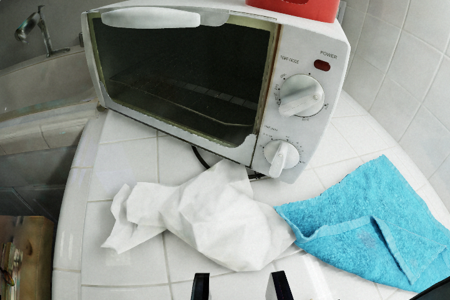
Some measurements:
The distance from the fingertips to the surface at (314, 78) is 0.156 m.
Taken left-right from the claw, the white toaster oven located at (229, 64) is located 0.001 m left.
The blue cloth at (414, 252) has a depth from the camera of 0.165 m.
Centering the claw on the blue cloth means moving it 0.250 m right and 0.098 m down.
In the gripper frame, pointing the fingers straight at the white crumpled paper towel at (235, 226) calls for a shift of 0.005 m right and 0.042 m down.
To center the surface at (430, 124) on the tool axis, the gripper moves 0.392 m right and 0.058 m up.
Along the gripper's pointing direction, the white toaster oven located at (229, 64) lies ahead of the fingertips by 0.134 m.
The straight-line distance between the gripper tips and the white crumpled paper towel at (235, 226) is 0.115 m.
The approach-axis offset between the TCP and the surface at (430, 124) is 0.191 m.
